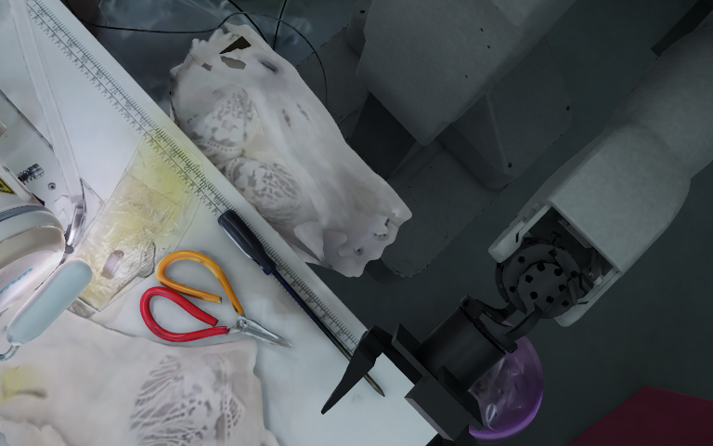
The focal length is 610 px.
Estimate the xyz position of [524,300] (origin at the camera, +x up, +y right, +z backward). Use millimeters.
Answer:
(-62, 135, -488)

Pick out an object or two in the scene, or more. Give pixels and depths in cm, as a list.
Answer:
- white flat strip (24,24): 71.0 cm
- black handled screwdriver (238,229): 68.3 cm

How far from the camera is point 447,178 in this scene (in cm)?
129.9

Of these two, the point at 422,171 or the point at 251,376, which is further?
the point at 422,171

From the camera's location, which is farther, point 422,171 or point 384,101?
point 422,171

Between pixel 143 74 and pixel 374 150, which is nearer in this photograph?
pixel 374 150

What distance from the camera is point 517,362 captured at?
135.1 centimetres

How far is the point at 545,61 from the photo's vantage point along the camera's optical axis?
3.851 feet

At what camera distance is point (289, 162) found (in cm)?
81.4

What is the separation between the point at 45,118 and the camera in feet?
2.273

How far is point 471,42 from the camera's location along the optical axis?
67.6 cm

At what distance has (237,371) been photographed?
2.138 feet

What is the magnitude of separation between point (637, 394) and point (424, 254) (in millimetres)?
698

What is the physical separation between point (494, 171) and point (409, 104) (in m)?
0.381

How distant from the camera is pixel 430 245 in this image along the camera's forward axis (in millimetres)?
1266

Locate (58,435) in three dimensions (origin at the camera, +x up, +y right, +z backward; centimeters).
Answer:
(-21.4, -30.1, -61.2)

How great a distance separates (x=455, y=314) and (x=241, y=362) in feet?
0.856

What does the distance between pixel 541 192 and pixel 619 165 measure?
0.225 ft
